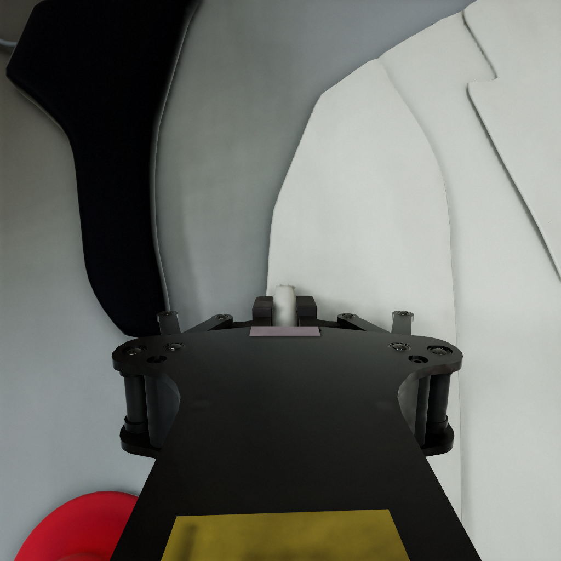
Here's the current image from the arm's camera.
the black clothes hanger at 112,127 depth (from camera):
20cm
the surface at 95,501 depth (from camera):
16cm
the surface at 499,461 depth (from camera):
16cm
